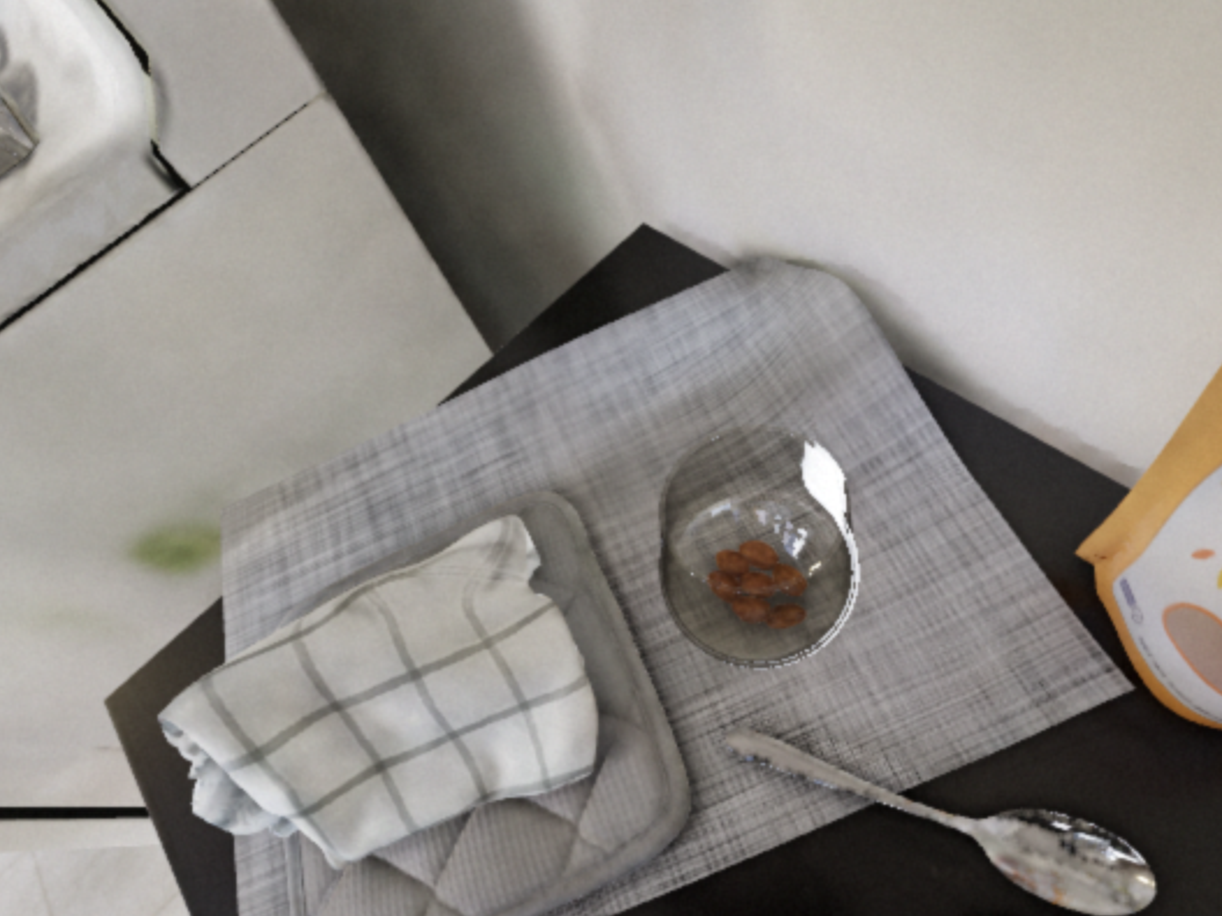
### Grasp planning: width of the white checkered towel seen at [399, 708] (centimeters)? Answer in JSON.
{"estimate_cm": 11.7}

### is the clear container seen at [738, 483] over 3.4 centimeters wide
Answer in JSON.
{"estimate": true}

